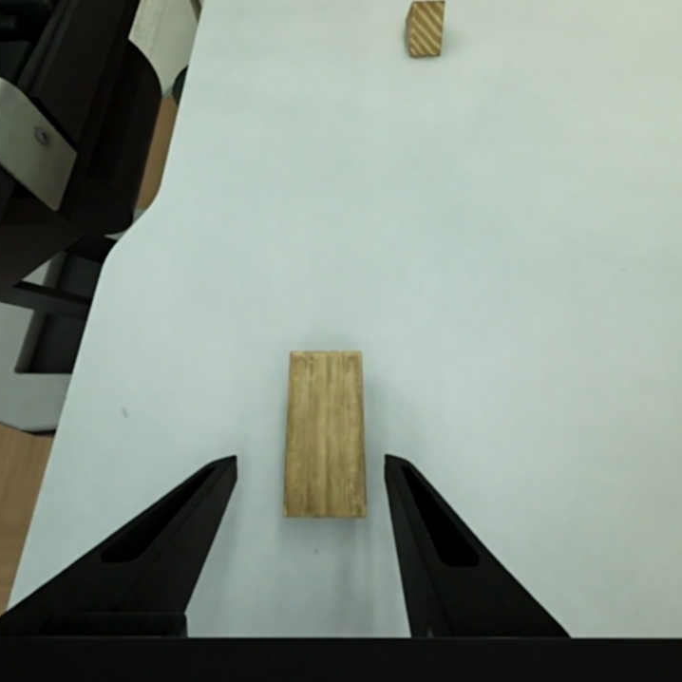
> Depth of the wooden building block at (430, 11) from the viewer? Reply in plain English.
It's roughly 9.9 inches from the lens.
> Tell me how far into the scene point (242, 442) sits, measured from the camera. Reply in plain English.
I'd estimate 6.6 inches.
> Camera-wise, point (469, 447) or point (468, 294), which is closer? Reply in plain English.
Point (469, 447) is the nearer one.
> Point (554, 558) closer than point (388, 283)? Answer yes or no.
yes
